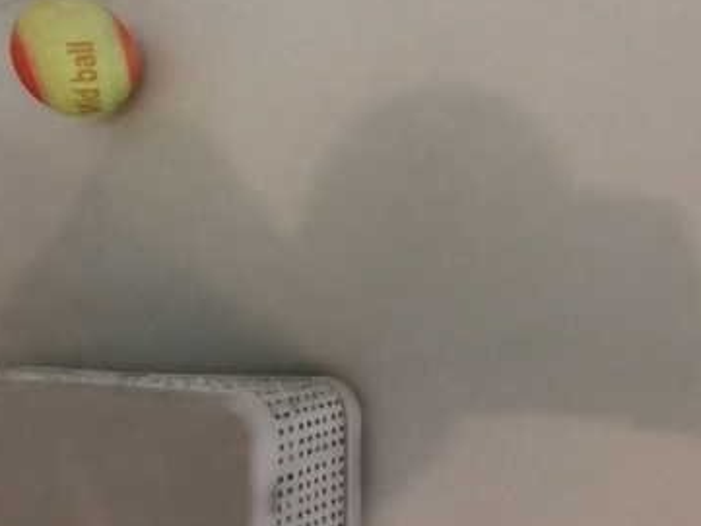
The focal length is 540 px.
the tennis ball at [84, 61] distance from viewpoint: 27.7 cm
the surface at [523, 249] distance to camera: 20.6 cm
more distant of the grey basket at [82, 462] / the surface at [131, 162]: the surface at [131, 162]
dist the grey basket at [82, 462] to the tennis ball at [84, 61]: 20.0 cm
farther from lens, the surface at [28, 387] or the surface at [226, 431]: the surface at [28, 387]
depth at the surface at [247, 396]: 18.2 cm
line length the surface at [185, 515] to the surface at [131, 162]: 21.4 cm
